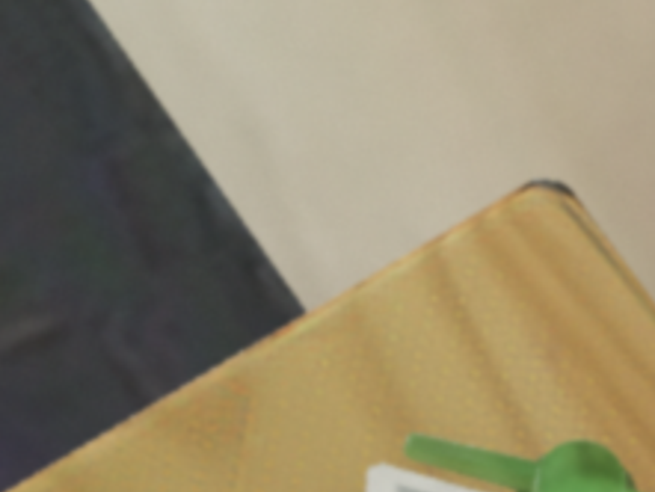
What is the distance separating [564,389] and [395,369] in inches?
1.33

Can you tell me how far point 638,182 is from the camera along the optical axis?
199.1 centimetres

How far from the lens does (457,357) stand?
3.074 feet

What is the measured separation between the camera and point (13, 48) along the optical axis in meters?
1.564

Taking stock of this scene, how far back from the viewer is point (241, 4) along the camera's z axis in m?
2.025

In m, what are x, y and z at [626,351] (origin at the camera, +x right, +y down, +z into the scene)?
(0.060, 0.021, 0.938)

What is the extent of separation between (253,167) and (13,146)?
45.0 cm

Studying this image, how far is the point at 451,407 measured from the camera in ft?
3.059

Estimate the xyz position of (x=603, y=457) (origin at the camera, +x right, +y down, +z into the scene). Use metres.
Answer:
(0.046, 0.036, 0.789)

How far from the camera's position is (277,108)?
2.005 m

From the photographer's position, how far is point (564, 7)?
2026 mm

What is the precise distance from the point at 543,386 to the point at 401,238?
104.5 cm

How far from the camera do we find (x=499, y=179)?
199.1cm

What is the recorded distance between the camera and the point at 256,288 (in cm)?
152.9

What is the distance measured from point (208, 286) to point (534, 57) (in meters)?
0.512

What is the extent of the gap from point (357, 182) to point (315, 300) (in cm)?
5.8

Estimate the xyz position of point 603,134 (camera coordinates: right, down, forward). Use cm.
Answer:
(11.7, -4.7, 200.0)

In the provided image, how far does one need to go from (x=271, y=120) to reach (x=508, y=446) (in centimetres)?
107.9
